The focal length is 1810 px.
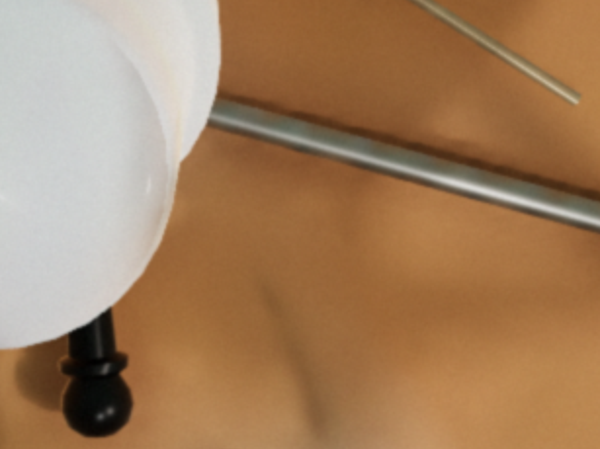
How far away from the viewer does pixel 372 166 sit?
0.182 meters

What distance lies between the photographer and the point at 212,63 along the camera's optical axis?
11.7cm

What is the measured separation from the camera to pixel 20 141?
0.263 feet

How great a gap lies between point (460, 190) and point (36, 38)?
0.107 m

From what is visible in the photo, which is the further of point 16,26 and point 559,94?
point 559,94

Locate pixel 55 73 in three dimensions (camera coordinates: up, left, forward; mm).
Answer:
(7, 11, 80)

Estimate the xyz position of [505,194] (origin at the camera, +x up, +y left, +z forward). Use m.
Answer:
(0.003, -0.020, 0.183)

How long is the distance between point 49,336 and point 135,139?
0.034 feet

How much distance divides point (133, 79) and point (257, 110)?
10.0 centimetres

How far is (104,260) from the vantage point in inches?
3.26

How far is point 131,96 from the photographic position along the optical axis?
3.21 inches

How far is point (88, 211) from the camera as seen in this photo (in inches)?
3.22

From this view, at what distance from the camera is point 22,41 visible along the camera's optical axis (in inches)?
3.16

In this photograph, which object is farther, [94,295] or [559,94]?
[559,94]

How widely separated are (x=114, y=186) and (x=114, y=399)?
0.105m

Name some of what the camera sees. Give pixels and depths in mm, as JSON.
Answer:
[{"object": "black bridge pin", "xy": [83, 405], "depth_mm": 184}]

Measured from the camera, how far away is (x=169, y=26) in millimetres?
101
